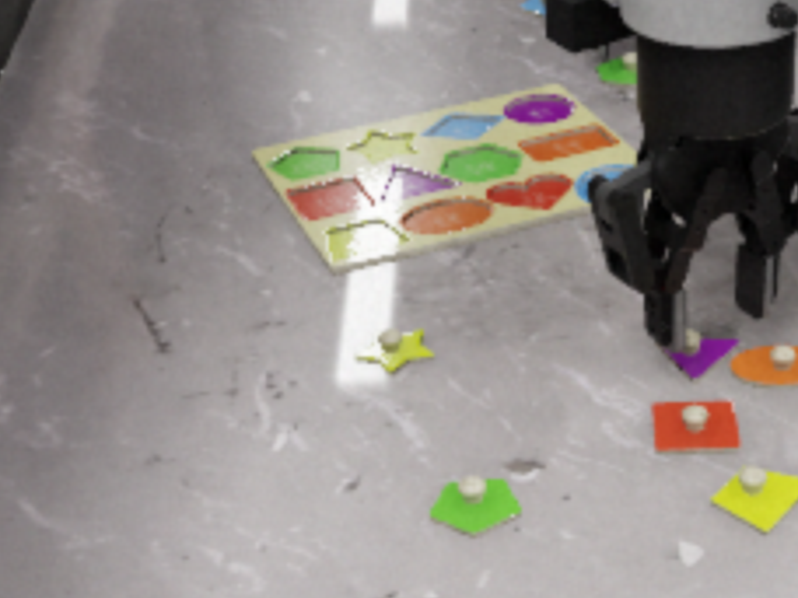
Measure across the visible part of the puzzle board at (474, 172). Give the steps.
True size ≈ 22.6 cm
Endpoints: (291, 213), (622, 140)
Size in the image = √((622 − 291)² + (213 − 140)²) = 339 px
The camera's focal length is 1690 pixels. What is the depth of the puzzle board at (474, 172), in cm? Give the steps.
Depth = focal length × true size ÷ size in the image = 1690 × 22.6 ÷ 339 = 112.7 cm
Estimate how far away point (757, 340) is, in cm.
90.9
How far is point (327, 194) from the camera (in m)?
1.073
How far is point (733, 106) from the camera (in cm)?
77.2
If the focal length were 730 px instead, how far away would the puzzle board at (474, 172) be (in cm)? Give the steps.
Depth = focal length × true size ÷ size in the image = 730 × 22.6 ÷ 339 = 48.7 cm
